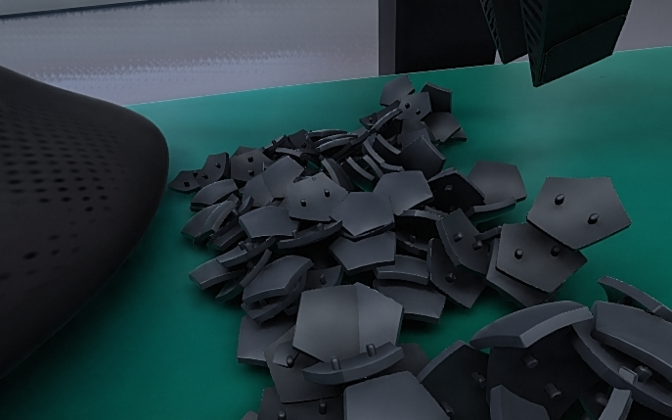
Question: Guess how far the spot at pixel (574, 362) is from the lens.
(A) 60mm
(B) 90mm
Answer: (A)

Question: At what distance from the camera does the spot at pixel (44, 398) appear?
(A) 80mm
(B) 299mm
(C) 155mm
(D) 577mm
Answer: (A)

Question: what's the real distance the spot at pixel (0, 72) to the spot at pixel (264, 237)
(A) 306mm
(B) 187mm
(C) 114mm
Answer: (C)

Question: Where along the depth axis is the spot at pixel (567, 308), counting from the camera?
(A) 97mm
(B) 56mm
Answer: (B)

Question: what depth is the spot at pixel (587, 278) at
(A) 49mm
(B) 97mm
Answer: (B)

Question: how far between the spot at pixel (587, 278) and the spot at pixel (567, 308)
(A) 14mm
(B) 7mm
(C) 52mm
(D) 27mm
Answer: (C)

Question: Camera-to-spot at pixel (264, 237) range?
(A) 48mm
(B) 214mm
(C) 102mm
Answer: (C)

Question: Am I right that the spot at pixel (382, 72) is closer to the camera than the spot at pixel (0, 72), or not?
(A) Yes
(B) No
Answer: (B)

